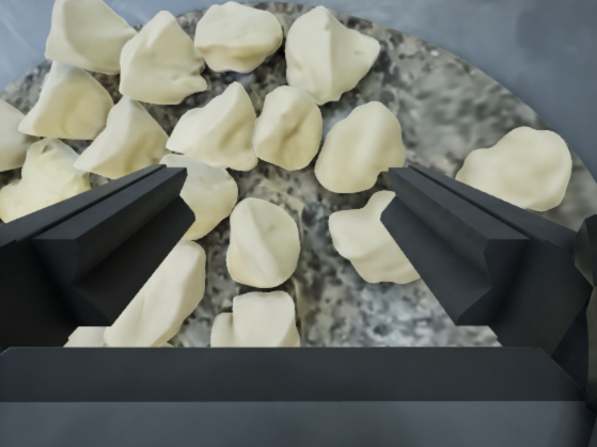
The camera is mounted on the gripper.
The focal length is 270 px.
deeper object, the point at x=525, y=21 vs the point at x=130, y=320: The point at x=525, y=21
closer one (the point at x=428, y=218, the point at x=296, y=162): The point at x=428, y=218
depth of the point at x=279, y=185: 0.182 m
